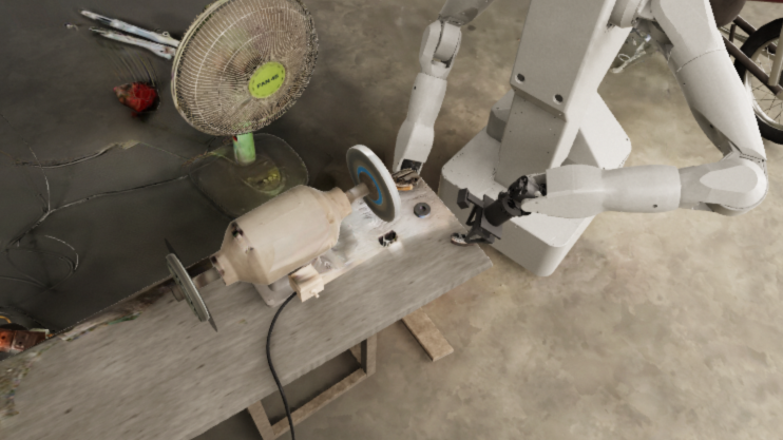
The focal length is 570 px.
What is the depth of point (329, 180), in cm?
221.8
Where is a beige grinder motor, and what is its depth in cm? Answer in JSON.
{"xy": [281, 253], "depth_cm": 122.8}
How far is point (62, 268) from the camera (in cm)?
189.5
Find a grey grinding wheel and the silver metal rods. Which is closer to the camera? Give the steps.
Grey grinding wheel: at (379, 187), depth ≈ 135.4 cm
Silver metal rods: at (169, 50), depth ≈ 253.4 cm
Compare the depths: 135.4 < 253.4
Answer: grey grinding wheel
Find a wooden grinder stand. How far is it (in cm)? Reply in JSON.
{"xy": [113, 393], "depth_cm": 122.2}
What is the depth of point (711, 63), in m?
1.22
